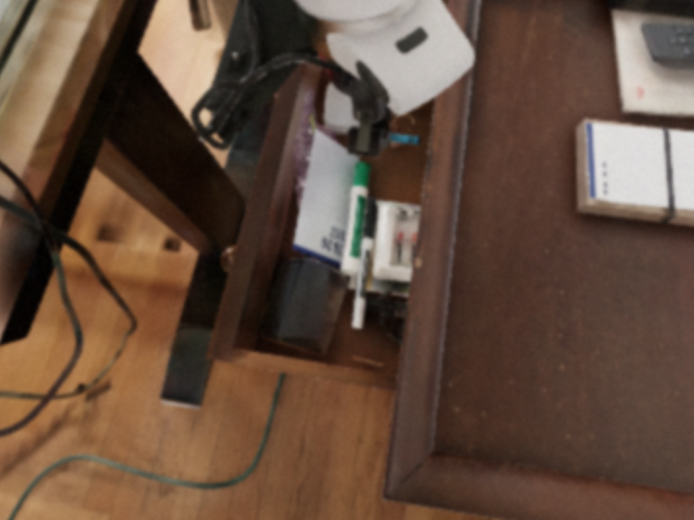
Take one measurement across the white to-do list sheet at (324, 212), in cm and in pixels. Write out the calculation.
True span ≈ 12.4 cm
Edge pixels: (316, 257), (337, 142)
Span in the image = √((337 - 316)² + (257 - 142)²) = 117 px
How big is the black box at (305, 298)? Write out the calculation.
True span ≈ 8.1 cm
Edge pixels: (290, 345), (318, 260)
Span in the image = √((318 - 290)² + (345 - 260)²) = 89 px
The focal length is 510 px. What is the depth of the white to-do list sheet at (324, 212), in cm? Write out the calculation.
Depth = focal length × true span / span in the image = 510 × 12.4 / 117 = 54.1 cm
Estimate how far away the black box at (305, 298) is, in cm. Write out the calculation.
Depth = focal length × true span / span in the image = 510 × 8.1 / 89 = 46.4 cm
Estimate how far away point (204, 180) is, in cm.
77.0
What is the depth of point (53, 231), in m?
0.388
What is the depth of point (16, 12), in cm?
39.0
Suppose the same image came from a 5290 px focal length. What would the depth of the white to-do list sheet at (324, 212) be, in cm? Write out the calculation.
Depth = focal length × true span / span in the image = 5290 × 12.4 / 117 = 560.6 cm
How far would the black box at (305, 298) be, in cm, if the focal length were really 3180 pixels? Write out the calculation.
Depth = focal length × true span / span in the image = 3180 × 8.1 / 89 = 289.4 cm
